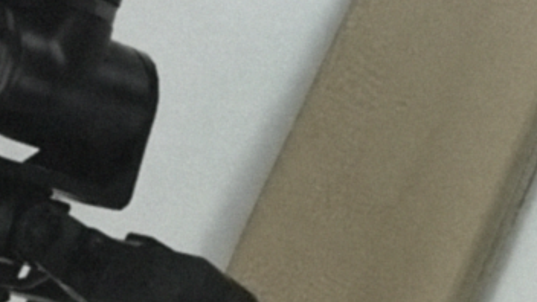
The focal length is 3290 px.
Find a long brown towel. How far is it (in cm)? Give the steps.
Pixel: (340, 266)
Endpoints: (274, 162), (498, 258)
Size in pixels = sqrt((498 - 274)**2 + (258 - 162)**2) = 244 px
True size ~ 16.7 cm
Depth = focal length * true size / size in pixels = 3290 * 16.7 / 244 = 225.2 cm
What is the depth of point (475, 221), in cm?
226.6
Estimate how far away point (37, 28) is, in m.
1.885
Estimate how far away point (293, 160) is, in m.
2.255
